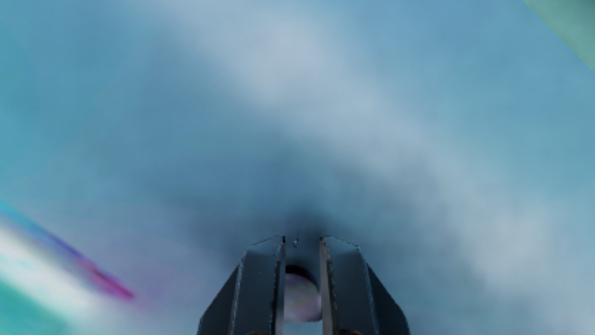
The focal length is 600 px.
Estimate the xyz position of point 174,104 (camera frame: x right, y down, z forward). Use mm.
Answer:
(-31, -16, 152)

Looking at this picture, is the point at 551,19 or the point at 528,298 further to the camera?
the point at 528,298

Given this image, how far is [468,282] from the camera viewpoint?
0.17 meters

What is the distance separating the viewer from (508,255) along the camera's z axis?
16.8 centimetres

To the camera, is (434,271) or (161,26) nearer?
(161,26)

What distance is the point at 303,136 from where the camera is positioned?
15.5cm

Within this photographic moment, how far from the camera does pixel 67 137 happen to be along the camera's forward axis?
0.511 ft

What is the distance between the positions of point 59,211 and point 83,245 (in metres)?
0.01

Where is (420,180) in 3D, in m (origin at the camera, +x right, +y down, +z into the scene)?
(0.033, 0.003, 0.160)

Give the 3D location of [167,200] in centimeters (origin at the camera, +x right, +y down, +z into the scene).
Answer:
(-3.5, 0.9, 16.2)

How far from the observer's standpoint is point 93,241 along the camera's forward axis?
16.7 cm

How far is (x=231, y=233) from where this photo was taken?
0.17 metres

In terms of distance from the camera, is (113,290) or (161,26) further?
(113,290)

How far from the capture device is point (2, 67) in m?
0.15

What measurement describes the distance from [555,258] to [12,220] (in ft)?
0.50

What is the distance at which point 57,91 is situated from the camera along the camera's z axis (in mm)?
151

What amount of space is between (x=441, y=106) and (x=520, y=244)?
0.155ft

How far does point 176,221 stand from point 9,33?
6.3 centimetres

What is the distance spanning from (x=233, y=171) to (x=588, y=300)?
110 mm

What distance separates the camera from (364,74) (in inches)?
5.89

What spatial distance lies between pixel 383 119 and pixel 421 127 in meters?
0.01
